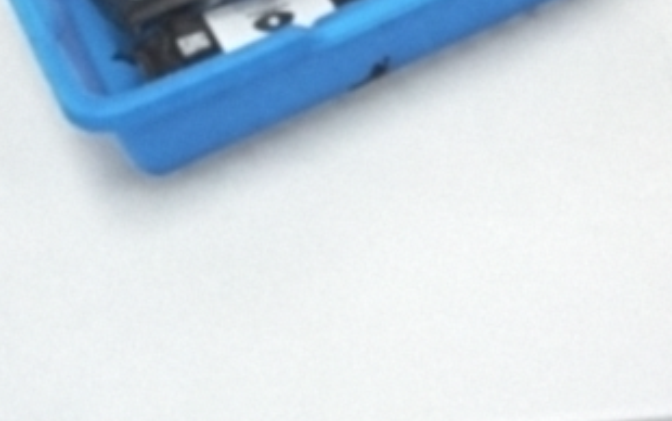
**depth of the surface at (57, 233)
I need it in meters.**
0.564

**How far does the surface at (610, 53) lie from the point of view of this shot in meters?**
0.583

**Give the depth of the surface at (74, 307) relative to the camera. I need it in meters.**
0.533

